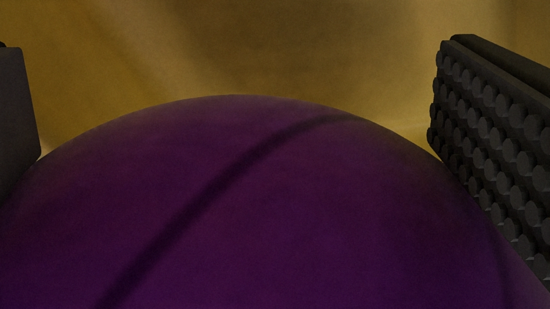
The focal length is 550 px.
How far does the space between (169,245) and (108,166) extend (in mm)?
20

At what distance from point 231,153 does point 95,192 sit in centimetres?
1.9

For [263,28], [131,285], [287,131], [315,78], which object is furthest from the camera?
[315,78]

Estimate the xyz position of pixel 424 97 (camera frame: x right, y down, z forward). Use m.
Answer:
(0.065, -0.025, 0.240)

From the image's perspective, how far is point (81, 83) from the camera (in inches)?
7.71

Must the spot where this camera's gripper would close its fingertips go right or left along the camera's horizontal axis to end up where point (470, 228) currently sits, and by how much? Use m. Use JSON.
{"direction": "right", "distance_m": 0.036}

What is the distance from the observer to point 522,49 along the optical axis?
0.636ft

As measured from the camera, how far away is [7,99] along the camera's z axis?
0.283 ft

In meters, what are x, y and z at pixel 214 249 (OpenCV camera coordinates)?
(-0.007, 0.011, 0.065)

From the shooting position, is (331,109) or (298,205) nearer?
(298,205)

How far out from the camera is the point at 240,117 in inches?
3.41

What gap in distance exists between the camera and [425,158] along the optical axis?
0.306ft

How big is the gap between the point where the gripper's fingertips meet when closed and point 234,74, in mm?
126

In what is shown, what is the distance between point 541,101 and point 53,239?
0.063m

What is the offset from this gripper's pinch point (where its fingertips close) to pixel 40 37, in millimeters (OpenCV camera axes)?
(-68, -23, 68)

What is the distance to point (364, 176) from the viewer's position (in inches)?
3.05

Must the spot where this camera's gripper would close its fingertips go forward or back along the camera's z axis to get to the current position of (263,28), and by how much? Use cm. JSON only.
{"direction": "forward", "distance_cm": 10.1}

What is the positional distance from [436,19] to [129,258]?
17.0 centimetres

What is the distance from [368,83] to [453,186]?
151mm

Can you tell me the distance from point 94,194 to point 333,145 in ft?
0.114

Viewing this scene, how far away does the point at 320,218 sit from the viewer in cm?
6.9

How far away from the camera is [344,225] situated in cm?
6.9

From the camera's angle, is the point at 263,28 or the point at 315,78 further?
the point at 315,78

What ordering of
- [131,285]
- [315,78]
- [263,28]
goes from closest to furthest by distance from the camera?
1. [131,285]
2. [263,28]
3. [315,78]

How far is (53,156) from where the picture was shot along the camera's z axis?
0.090 m

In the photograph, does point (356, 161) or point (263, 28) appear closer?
point (356, 161)

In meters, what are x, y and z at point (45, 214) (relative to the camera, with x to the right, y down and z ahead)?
(-0.031, 0.008, 0.074)
